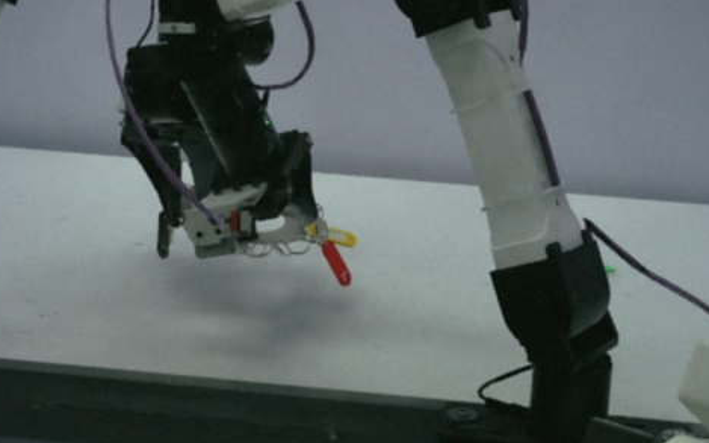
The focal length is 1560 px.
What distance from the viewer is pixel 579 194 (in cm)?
200.3

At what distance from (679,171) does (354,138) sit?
41.8 cm

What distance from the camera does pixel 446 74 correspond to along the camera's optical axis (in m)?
1.210

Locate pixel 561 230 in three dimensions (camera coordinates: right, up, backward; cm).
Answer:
(16.0, -0.7, -120.4)

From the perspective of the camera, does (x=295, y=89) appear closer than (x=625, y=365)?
No

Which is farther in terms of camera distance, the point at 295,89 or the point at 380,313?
the point at 295,89

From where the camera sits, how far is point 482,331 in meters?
1.487

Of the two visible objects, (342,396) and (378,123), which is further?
(378,123)

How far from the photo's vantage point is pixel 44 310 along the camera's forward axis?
1.488m

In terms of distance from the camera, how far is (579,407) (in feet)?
3.961

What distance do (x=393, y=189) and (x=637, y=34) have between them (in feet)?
1.181

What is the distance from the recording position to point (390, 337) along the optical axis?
4.793ft

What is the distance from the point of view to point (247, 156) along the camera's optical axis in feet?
4.526

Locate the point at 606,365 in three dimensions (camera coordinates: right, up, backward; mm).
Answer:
(198, -113, -1225)

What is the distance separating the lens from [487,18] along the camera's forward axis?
3.880ft

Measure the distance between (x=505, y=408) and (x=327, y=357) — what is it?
0.215 metres

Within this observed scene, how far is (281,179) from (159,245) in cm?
22.3
